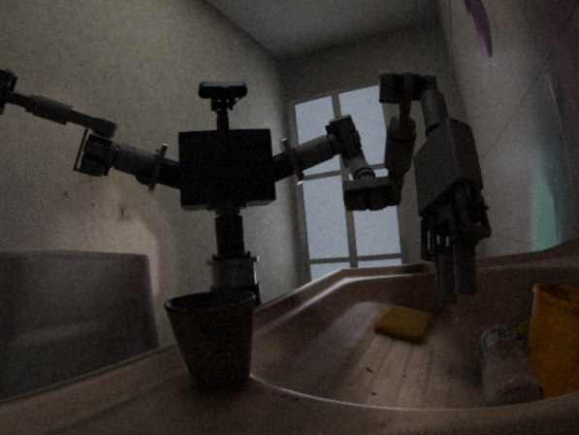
<question>i need the depth for the point at (394, 167)
Measure in cm. Number only.</question>
<answer>59.0</answer>
<question>depth from camera for the small grey cup at pixel (226, 354)
Measure in cm. Number only.</question>
<answer>18.6</answer>
<question>Could you estimate how far the yellow sponge at pixel (416, 320) is from the camera? Measure in cm. Number only.</question>
<answer>42.9</answer>
<question>Checking: how far is the purple hanging cloth at pixel (483, 32) from the small grey cup at pixel (226, 354)? Measure in cm. Number only.</question>
<answer>71.2</answer>
<question>80 centimetres: is the purple hanging cloth at pixel (483, 32) farther than that from the camera?</question>
<answer>nope</answer>
<question>What's the range from the camera to the point at (159, 158)? Measure in cm. Number only.</question>
<answer>83.3</answer>
